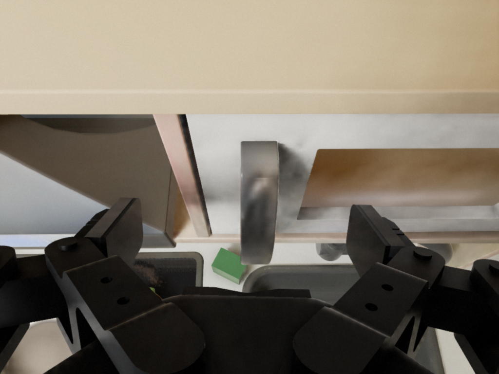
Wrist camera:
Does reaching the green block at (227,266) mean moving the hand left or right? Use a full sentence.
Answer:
From the hand's current position, the green block at (227,266) is to the left.
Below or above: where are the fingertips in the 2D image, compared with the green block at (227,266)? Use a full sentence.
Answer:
In the 2D image, the fingertips are above the green block at (227,266).
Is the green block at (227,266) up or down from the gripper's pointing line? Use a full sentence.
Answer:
To aim directly at the green block at (227,266), the end effector must shift, in its own frame, down.
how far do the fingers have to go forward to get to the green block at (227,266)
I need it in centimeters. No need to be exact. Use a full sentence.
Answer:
Only counting the approach direction, the green block at (227,266) is forward of the fingertip plane by 25 centimeters.
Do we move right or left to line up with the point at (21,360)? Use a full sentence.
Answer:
With the gripper as reference, the point at (21,360) sits to the left.
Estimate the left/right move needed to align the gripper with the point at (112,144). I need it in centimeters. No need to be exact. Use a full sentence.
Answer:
The arm's lateral step to align the jaws with the point at (112,144) is 8 centimeters left.
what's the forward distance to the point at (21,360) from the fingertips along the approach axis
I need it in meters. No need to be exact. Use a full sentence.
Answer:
To be level with the point at (21,360), the gripper must still advance 0.19 meters.
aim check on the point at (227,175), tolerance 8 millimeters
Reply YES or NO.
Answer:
NO
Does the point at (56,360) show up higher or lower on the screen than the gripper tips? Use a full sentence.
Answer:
In the image, the point at (56,360) appears lower than the gripper tips.
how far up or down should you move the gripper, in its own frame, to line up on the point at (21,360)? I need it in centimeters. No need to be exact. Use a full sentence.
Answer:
In the tool frame, the vertical correction needed to align with the point at (21,360) is 27 centimeters down.
